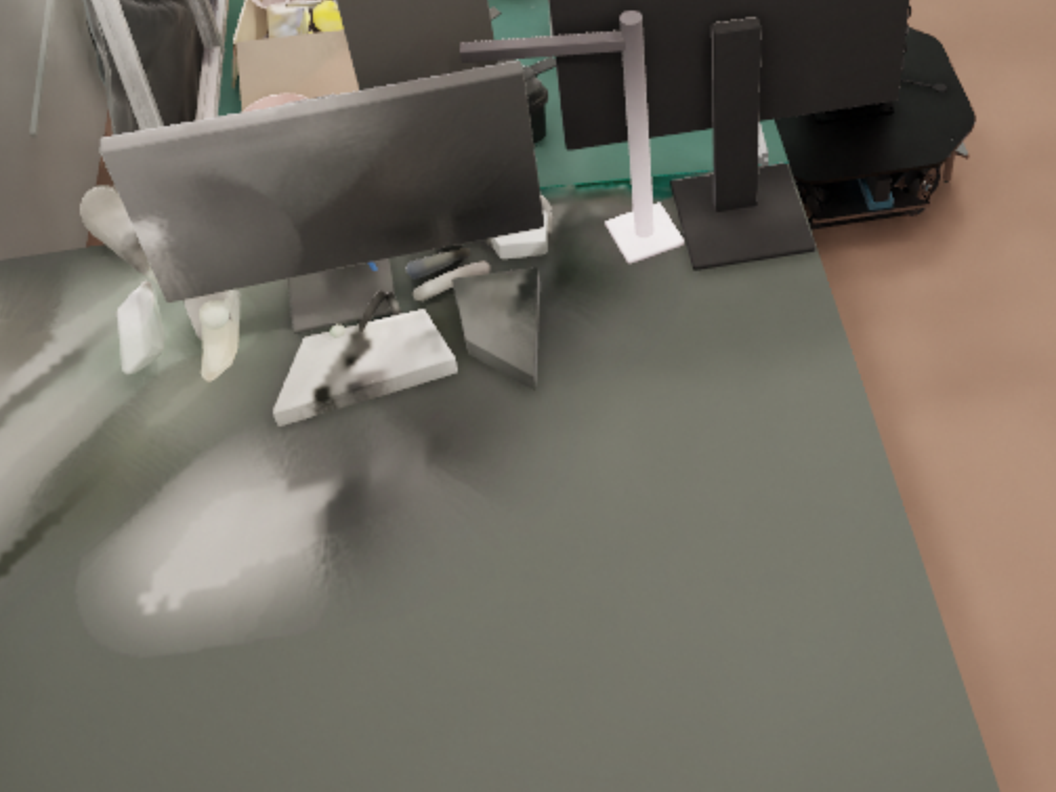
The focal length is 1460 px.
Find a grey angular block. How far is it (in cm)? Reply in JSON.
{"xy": [513, 311], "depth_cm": 223.9}
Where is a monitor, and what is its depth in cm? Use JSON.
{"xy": [366, 164], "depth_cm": 208.3}
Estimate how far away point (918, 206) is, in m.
3.221
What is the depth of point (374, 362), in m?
2.193
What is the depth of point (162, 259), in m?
2.128
